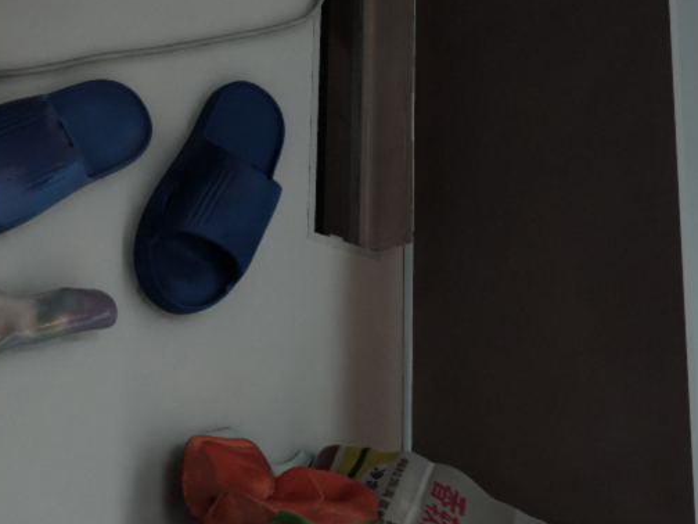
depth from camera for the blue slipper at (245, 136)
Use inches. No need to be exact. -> 43
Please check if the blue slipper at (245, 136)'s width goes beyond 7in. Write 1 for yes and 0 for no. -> 0
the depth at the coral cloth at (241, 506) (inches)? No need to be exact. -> 36
